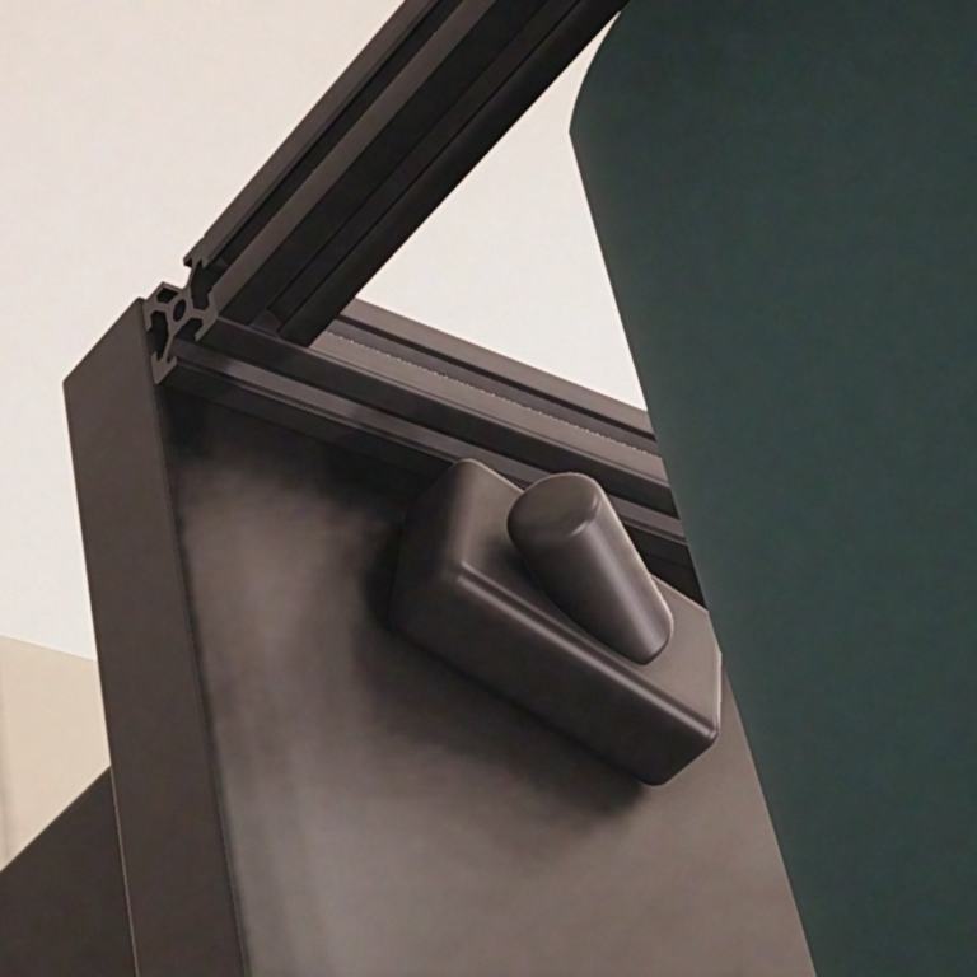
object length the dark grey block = 7 cm
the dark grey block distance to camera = 47 cm
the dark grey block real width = 4 cm
